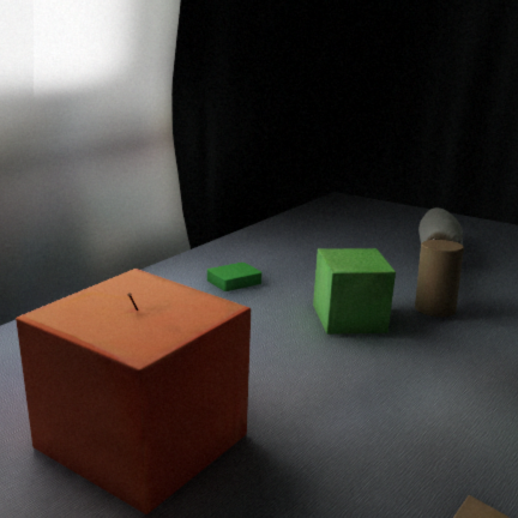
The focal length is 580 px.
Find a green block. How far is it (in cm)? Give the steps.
Pixel: (252, 277)
Opposite edges: (207, 281), (261, 271)
Size in the image = √((261 - 207)² + (281 - 271)²) = 55 px
Real size ≈ 5.9 cm
Distance from the camera = focal length × real size / size in the image = 580 × 5.9 / 55 = 62.2 cm
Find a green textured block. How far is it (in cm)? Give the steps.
Pixel: (353, 278)
Opposite edges: (354, 248), (354, 333)
Size in the image = 333 - 248 = 85 px
Real size ≈ 8.2 cm
Distance from the camera = focal length × real size / size in the image = 580 × 8.2 / 85 = 56.0 cm
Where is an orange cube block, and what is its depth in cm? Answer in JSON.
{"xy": [124, 367], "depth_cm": 30.4}
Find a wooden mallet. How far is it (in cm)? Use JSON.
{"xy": [444, 285], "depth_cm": 54.7}
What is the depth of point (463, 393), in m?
0.446
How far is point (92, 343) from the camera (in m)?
0.322
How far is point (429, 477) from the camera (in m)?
0.362
